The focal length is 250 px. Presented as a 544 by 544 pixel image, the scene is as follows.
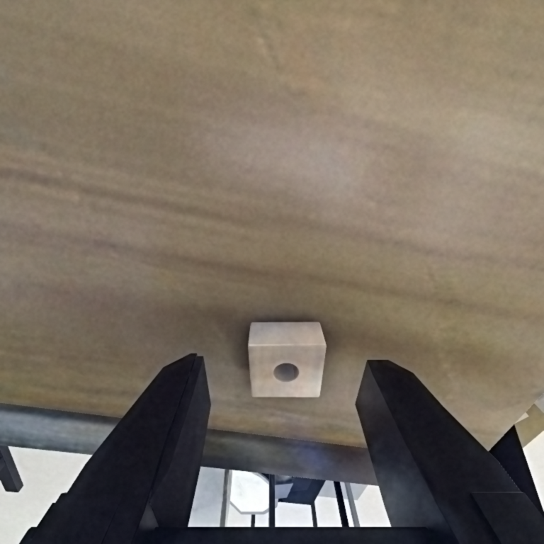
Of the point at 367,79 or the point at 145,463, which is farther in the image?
the point at 367,79

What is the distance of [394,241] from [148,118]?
9.3 cm

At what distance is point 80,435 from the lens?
0.484 ft

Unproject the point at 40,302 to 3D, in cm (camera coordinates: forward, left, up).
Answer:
(10.5, 9.7, -1.3)

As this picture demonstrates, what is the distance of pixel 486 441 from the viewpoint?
14.7 centimetres

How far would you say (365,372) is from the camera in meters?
0.080

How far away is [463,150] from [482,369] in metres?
0.104

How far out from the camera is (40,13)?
6.6 cm

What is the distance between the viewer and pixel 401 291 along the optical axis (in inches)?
4.06

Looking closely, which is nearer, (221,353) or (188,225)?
(188,225)

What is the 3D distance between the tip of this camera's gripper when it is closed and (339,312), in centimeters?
3.9

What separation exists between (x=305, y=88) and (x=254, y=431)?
0.527 ft

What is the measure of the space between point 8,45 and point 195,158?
5.6cm

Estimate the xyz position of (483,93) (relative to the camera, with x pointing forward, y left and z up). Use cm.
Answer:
(7.4, -6.3, 5.3)

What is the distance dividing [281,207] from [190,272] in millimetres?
44

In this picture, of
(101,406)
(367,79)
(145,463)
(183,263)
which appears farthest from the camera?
(101,406)

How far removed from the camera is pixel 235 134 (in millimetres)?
79

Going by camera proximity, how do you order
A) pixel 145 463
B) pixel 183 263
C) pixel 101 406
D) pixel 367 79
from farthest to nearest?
pixel 101 406 → pixel 183 263 → pixel 367 79 → pixel 145 463

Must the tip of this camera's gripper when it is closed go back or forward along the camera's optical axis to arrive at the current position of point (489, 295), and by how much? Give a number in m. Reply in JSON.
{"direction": "forward", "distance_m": 0.020}

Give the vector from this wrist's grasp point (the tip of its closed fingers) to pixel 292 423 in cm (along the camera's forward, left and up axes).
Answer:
(5.5, -0.7, -4.7)

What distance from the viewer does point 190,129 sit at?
0.256ft

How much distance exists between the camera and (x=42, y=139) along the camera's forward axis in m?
0.079

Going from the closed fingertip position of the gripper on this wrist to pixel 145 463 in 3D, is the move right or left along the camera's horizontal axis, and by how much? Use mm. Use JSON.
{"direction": "left", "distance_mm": 29}

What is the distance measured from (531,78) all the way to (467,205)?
0.037 m

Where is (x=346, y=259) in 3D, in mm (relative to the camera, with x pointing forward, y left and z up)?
(97, -29, 5)

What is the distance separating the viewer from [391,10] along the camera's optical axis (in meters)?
0.066

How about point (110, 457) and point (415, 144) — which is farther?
point (415, 144)
